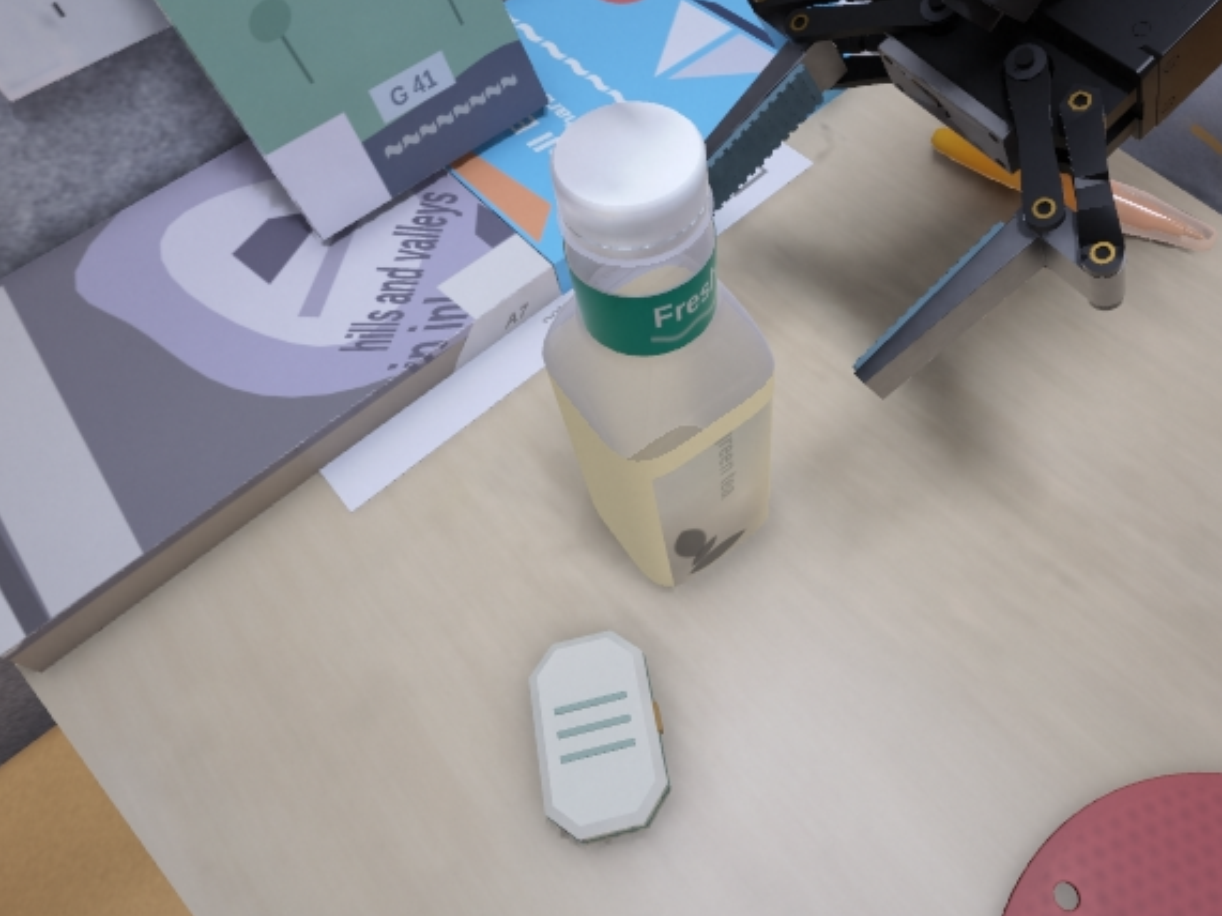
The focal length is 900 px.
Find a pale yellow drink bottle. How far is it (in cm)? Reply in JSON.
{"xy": [685, 397], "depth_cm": 25.2}
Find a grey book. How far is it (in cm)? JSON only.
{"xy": [204, 349], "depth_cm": 41.0}
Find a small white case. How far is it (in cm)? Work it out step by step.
Pixel: (621, 743)
Endpoints: (537, 746), (662, 729)
Size in pixels = √((662 - 537)² + (746 - 729)²) = 126 px
Physical size ≈ 4.4 cm
Depth = focal length × physical size / size in pixels = 900 × 4.4 / 126 = 31.4 cm
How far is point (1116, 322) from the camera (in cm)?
41.7
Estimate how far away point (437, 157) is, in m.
0.45
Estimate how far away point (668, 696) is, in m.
0.34
